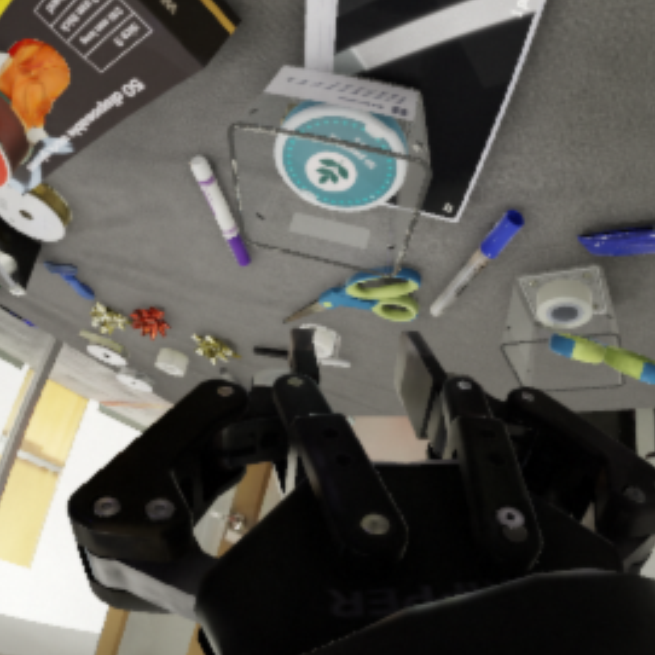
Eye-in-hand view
depth to the point at (x=107, y=472) - 84 mm
depth to the black box at (x=114, y=37) - 207 mm
depth to the clear plastic box at (x=354, y=114) - 227 mm
depth to the point at (x=598, y=194) - 308 mm
depth to the point at (x=90, y=279) - 606 mm
